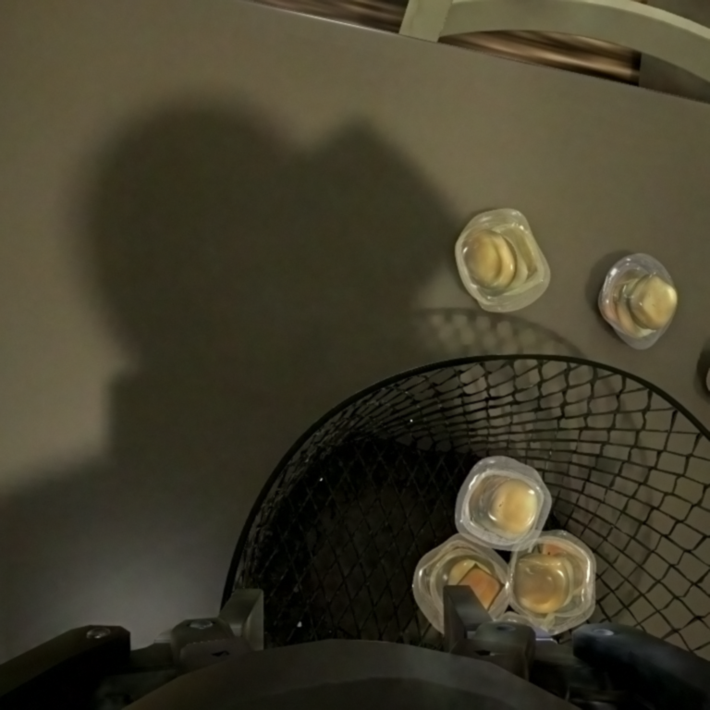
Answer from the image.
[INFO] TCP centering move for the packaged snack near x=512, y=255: 0.07 m right, then 0.13 m up
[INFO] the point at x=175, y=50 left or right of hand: left
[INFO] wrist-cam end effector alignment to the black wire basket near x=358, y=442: 0.00 m right, then 0.04 m up
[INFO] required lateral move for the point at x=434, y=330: right
